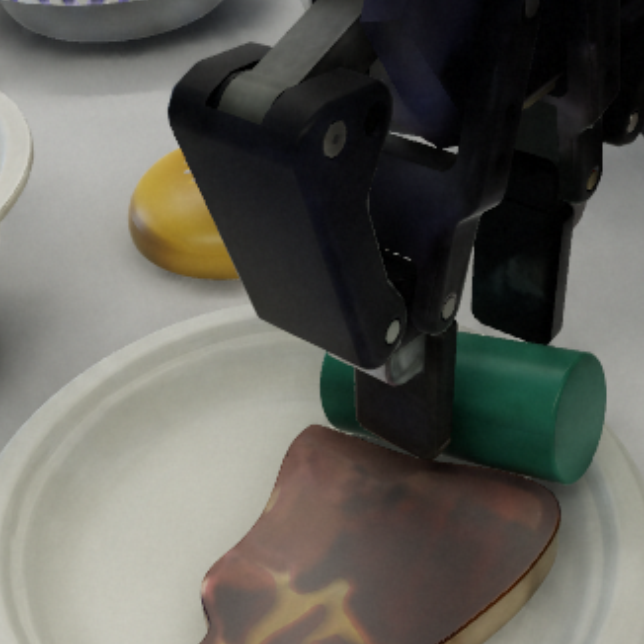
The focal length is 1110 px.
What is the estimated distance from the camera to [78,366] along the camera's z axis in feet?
1.026

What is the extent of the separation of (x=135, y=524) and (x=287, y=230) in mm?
116

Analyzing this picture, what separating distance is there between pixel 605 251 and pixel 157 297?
0.139 meters

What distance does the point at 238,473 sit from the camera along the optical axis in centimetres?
27.3

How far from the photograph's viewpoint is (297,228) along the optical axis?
169 mm

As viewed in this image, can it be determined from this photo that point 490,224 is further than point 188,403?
No

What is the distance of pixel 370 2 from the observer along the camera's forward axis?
167 millimetres

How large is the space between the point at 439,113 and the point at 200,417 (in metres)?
0.126

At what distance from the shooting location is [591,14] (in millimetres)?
203

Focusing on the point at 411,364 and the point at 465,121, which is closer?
the point at 465,121

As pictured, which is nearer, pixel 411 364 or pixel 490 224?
pixel 411 364

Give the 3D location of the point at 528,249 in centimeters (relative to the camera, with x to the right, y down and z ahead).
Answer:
(4.7, -1.7, 25.7)

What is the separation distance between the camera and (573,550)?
245 millimetres

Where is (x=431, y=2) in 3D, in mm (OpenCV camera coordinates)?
(17, -49, 172)

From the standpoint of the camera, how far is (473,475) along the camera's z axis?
0.253 meters

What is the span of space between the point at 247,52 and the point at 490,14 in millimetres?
41

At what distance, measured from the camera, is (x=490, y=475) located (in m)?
0.252
